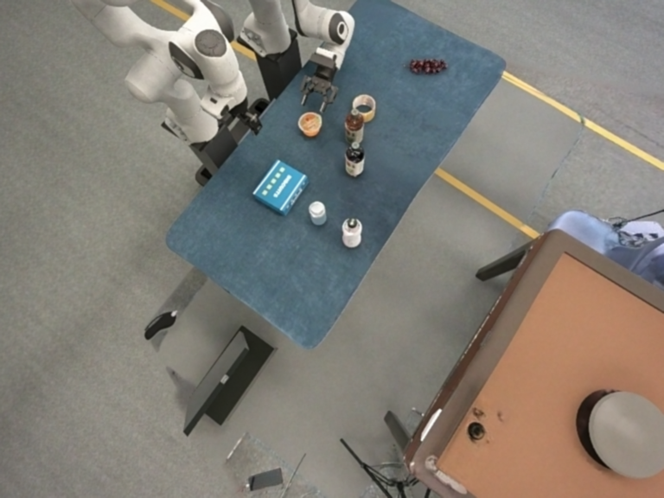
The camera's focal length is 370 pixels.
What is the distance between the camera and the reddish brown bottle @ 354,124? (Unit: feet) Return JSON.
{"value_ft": 4.3}
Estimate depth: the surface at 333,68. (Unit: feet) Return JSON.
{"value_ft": 4.3}
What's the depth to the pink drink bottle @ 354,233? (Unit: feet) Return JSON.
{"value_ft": 3.9}
